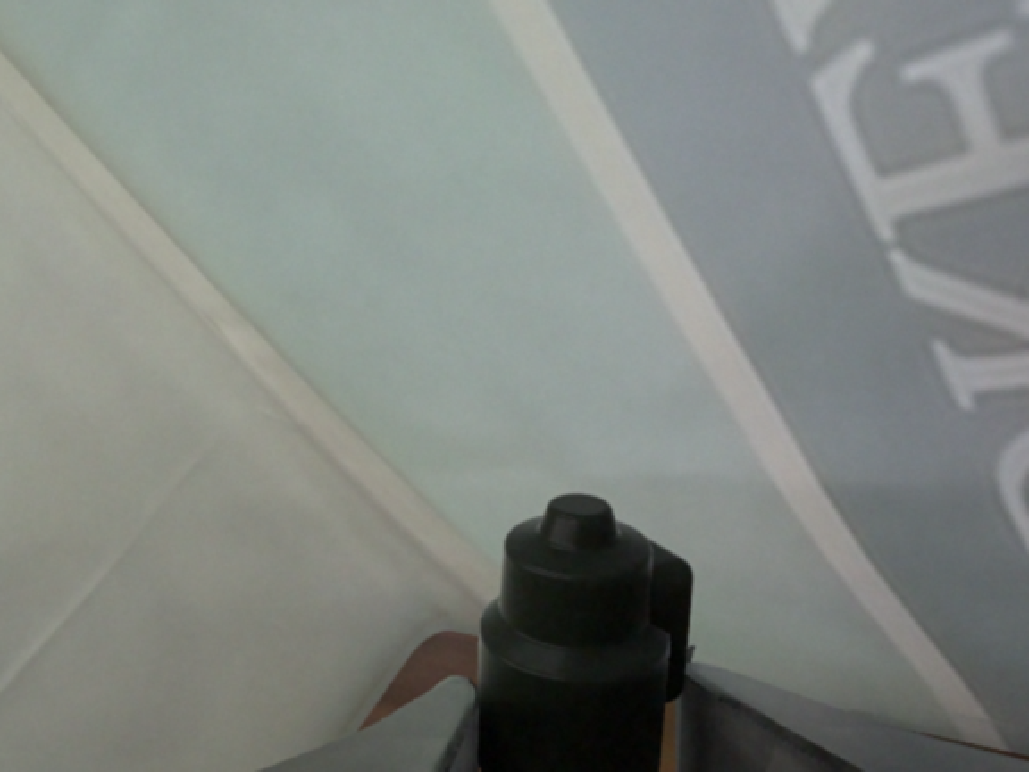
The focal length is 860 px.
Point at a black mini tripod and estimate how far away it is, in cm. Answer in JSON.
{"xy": [574, 574], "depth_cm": 7.7}
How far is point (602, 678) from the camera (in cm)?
7.7
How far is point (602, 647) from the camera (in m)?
0.08
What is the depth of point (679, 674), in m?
0.09
